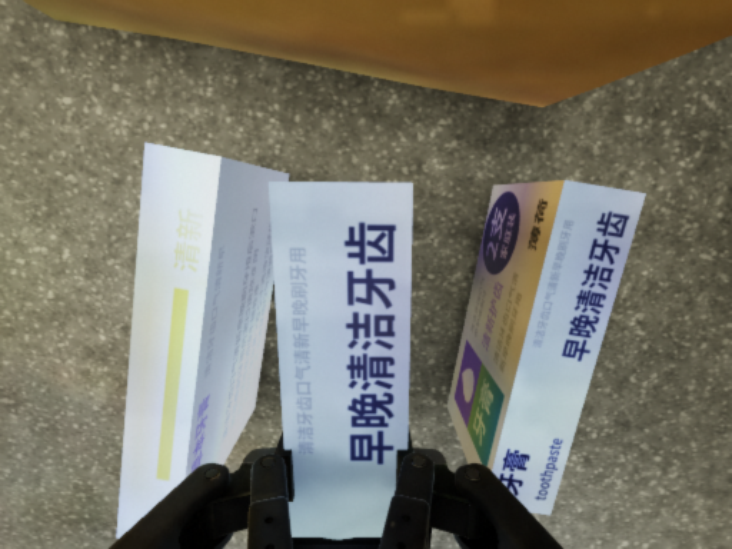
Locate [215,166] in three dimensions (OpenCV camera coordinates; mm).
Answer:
(-77, -55, 192)

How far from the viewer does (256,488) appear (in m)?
0.125

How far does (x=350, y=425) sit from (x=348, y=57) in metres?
0.271

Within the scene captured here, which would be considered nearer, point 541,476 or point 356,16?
point 356,16

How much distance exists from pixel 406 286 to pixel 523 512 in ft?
0.260

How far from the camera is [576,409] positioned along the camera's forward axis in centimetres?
25.2

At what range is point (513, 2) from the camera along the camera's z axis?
17.3 cm

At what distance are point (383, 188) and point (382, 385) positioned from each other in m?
0.073

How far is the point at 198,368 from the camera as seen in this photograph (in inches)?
8.49

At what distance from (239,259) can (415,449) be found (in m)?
0.166

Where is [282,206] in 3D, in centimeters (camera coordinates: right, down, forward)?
(-2.9, -2.3, 12.9)

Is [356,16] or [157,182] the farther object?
[356,16]

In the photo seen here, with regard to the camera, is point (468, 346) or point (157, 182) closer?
point (157, 182)

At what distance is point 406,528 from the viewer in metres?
0.105

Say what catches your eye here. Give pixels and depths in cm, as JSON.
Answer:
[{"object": "box", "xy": [350, 295], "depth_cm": 13.5}]

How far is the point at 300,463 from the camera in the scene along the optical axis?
0.150 meters

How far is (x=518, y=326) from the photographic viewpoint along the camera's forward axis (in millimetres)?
254

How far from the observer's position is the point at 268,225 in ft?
1.010
